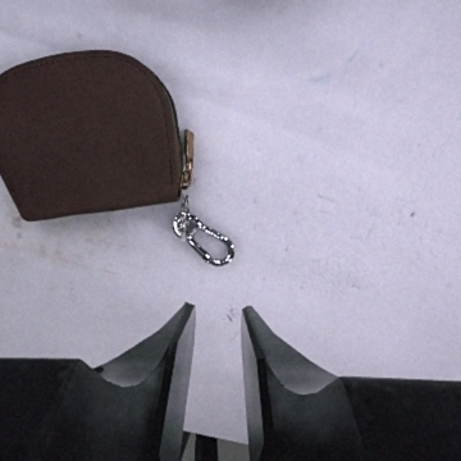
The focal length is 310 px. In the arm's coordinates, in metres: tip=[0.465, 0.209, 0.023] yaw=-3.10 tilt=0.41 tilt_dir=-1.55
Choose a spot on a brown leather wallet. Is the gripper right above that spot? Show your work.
Brown leather wallet: pixel (56, 113)
Where the gripper would land: (218, 240)
Offset right in the picture ≈ -0.091 m
Offset up in the picture ≈ 0.081 m
Picture right, in the arm's axes = (cos(yaw), sin(yaw)) = (cos(-3.10), sin(-3.10)) = (-0.999, -0.042)
Picture up, in the arm's axes = (-sin(yaw), cos(yaw)) = (0.042, -0.999)
Move = offset right × picture right + offset up × picture up = -0.091 × (-0.999, -0.042) + 0.081 × (0.042, -0.999) = (0.094, -0.077) m
New position = tip + move = (0.465, 0.209) + (0.094, -0.077) = (0.559, 0.132) m
Length of the move = √(0.094² + (-0.077)²) = 0.122 m
Lined up (within 0.02 m)? 0.122 ≥ 0.02, so no
